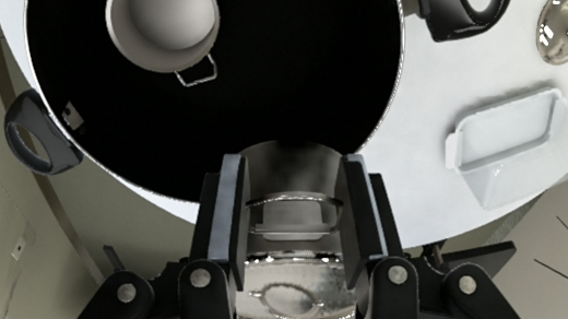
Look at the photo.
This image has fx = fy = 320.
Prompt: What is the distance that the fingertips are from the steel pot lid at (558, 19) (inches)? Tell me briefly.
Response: That's about 13.2 inches.

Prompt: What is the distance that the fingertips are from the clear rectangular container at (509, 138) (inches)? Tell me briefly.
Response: That's about 10.5 inches.

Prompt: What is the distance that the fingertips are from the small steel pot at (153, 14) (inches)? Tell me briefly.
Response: That's about 8.2 inches.

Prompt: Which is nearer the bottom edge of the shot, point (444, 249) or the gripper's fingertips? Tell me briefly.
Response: Point (444, 249) is nearer the bottom of the shot than the gripper's fingertips.

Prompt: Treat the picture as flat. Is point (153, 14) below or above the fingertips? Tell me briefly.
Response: Point (153, 14) appears above the fingertips in the picture.

